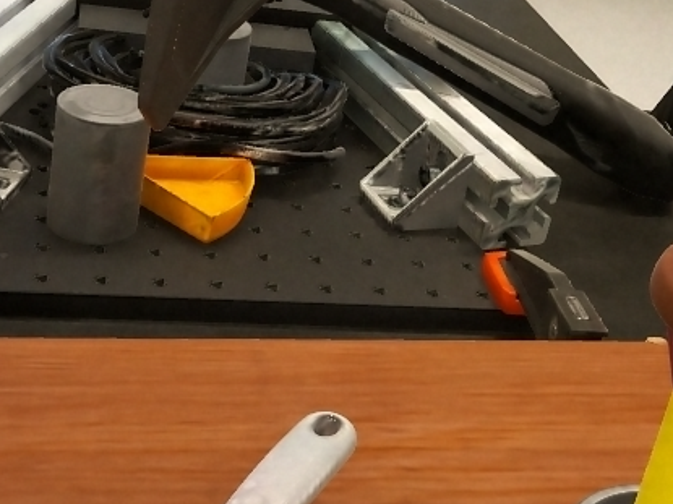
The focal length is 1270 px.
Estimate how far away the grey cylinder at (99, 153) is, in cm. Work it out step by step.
Real size ≈ 7.3 cm
Edge pixels: (92, 244), (106, 84)
Size in the image = sqrt((106 - 92)^2 + (244 - 84)^2) = 161 px
Distance = focal length * real size / size in the image = 1270 * 7.3 / 161 = 57.6 cm
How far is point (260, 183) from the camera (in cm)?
66.3
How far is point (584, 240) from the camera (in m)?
0.69
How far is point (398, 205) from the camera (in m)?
0.65
